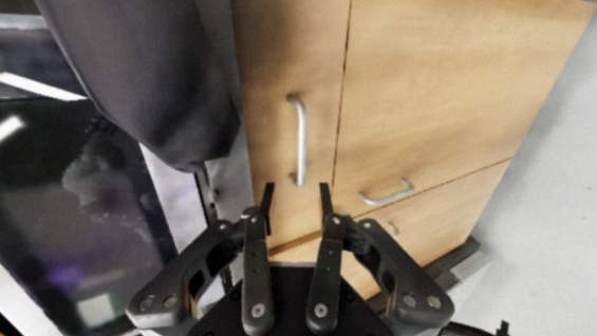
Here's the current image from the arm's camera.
Question: Along the viewing direction, how far away is the spot at pixel (596, 32)? Roughly is fine.
Answer: ~47 cm

Question: Along the viewing direction, how far away is the spot at pixel (163, 224)? Roughly is fine.
Answer: ~38 cm

Question: Along the viewing direction, how far away is the door at (429, 69)? Roughly is fine.
Answer: ~29 cm

Question: Along the viewing direction, how far away is the spot at pixel (376, 162)? Roughly is fine.
Answer: ~33 cm

Question: Along the viewing direction, how far away is the spot at pixel (583, 25)? Roughly is fine.
Answer: ~41 cm

